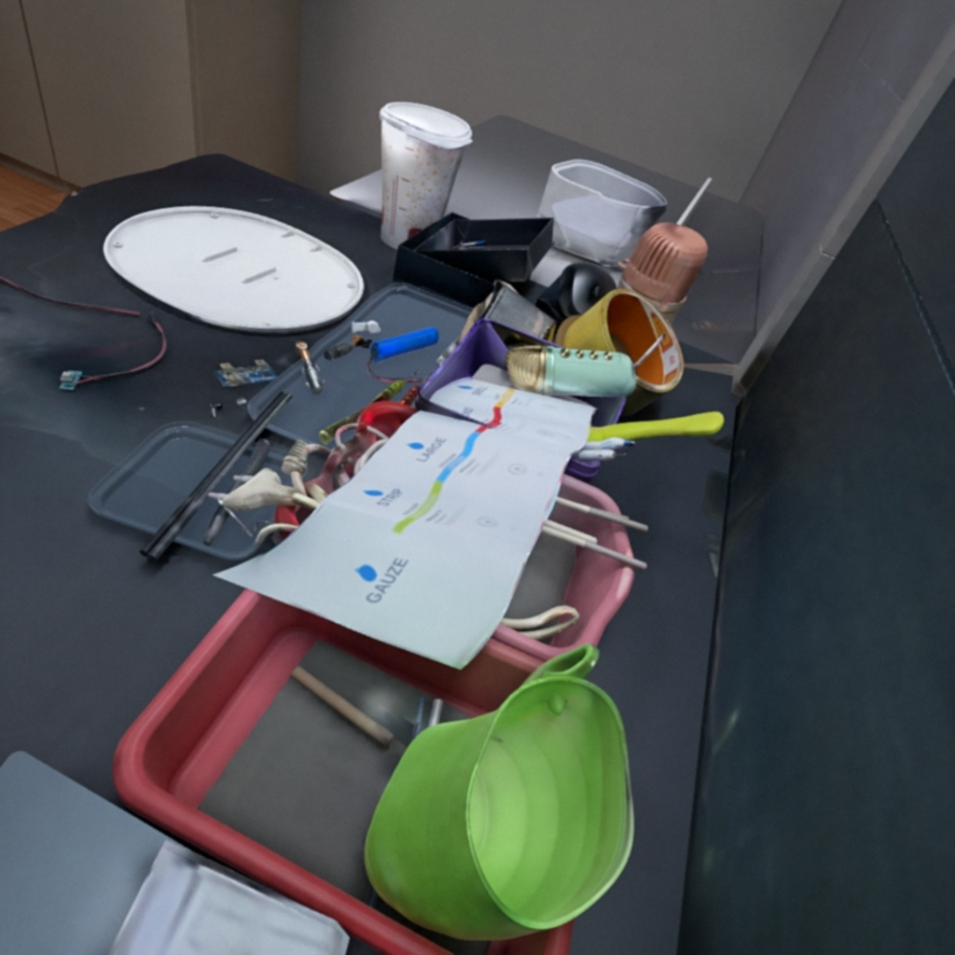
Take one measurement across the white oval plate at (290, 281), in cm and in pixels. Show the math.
Actual span ~ 22.4 cm
Edge pixels: (106, 238), (359, 301)
Span in pixels = sqrt((359 - 106)**2 + (301 - 238)**2) = 261 px
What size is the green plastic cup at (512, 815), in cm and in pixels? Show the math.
Actual span ~ 10.4 cm
Edge pixels: (376, 892), (627, 752)
Span in pixels = sqrt((627 - 376)**2 + (892 - 752)**2) = 287 px
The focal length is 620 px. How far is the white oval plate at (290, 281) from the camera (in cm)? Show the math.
Depth = focal length * actual span / span in pixels = 620 * 22.4 / 261 = 53.2 cm
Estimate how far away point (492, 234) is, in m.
0.68
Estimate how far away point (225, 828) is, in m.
0.22
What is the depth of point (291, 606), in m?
0.31
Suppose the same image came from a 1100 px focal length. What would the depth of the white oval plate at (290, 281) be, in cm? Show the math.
Depth = focal length * actual span / span in pixels = 1100 * 22.4 / 261 = 94.4 cm
